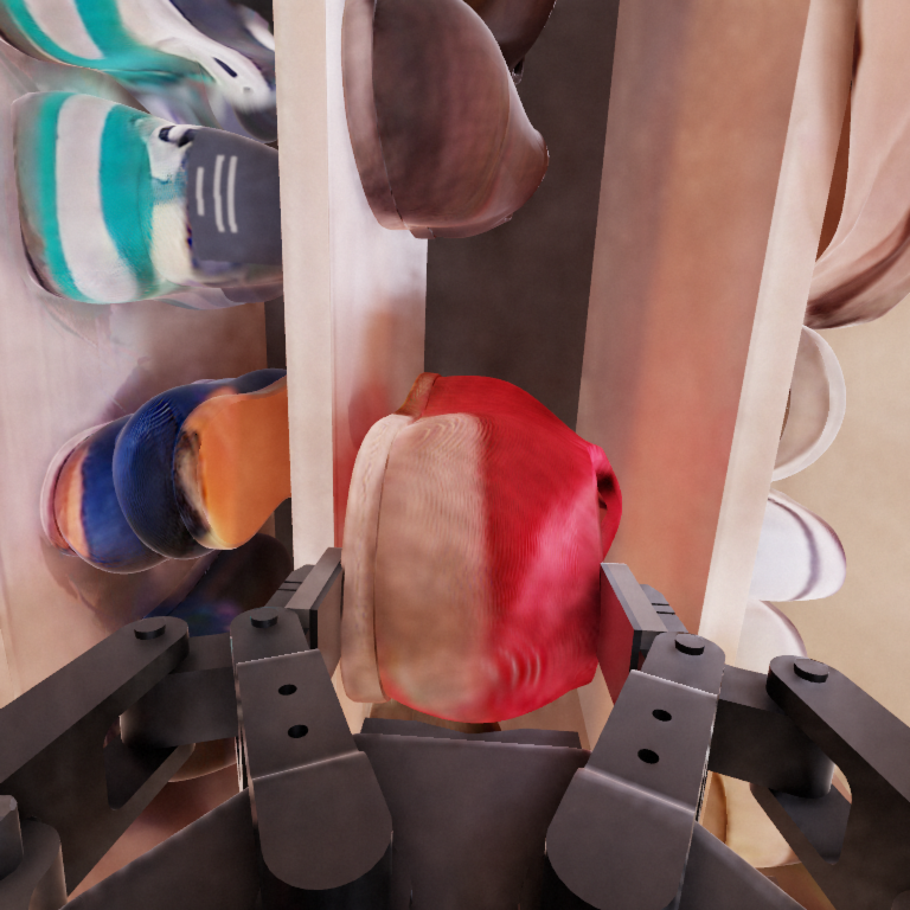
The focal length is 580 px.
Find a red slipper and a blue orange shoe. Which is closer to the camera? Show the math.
Red slipper: pixel (448, 621), depth ≈ 13.1 cm
Blue orange shoe: pixel (194, 467), depth ≈ 26.7 cm
Comparison: 13.1 < 26.7
Closer to the camera: red slipper
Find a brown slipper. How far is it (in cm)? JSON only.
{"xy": [436, 173], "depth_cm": 23.9}
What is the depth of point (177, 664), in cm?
10.0
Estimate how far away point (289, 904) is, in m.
0.050
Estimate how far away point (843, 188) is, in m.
0.349
